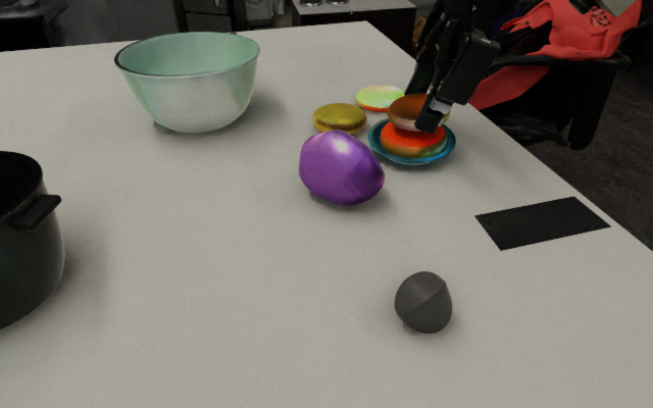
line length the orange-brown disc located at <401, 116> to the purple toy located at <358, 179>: 11.0 cm
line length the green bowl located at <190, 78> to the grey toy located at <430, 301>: 32.8 cm
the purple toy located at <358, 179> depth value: 38.4 cm
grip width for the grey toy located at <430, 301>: 4.3 cm
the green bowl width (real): 13.8 cm
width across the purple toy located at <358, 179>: 8.0 cm
